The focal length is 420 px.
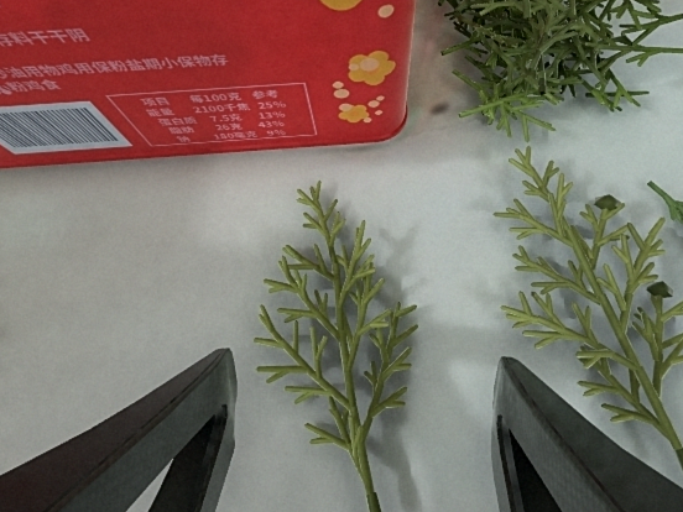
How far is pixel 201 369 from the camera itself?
9.2cm

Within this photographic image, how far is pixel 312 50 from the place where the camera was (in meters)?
0.115

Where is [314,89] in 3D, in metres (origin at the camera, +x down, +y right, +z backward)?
(-0.055, -0.007, -0.131)

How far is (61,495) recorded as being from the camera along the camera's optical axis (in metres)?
0.056

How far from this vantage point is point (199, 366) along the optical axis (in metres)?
0.093

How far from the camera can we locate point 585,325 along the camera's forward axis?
0.119 meters

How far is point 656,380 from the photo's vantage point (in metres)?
0.117

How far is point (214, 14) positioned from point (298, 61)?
25 mm

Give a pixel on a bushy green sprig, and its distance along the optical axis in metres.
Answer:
[541,15], 0.134 metres

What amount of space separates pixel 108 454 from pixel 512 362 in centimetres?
7.5

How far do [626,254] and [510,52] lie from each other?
85 mm

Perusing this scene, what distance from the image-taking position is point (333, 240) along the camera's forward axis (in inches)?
5.68

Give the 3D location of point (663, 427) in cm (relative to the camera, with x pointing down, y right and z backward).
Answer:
(4.6, 8.9, -11.3)

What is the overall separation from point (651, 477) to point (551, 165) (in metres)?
0.105

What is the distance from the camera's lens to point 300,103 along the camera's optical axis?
0.450 feet
